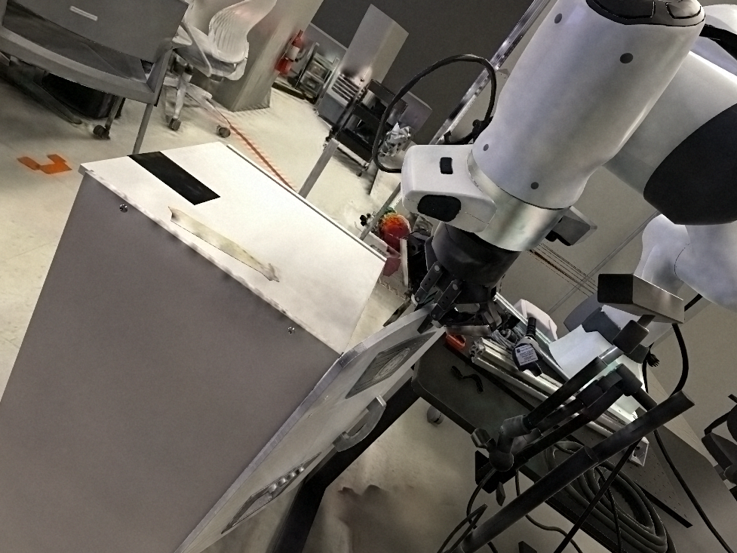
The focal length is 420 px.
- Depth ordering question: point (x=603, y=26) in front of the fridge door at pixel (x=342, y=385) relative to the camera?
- Yes
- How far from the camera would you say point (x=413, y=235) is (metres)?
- 0.432m
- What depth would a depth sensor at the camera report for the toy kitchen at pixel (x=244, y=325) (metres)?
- 0.408m
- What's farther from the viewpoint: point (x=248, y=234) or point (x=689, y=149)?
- Point (x=248, y=234)
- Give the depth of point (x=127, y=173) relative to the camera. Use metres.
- 0.416m
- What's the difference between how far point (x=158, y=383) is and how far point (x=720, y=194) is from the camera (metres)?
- 0.200m
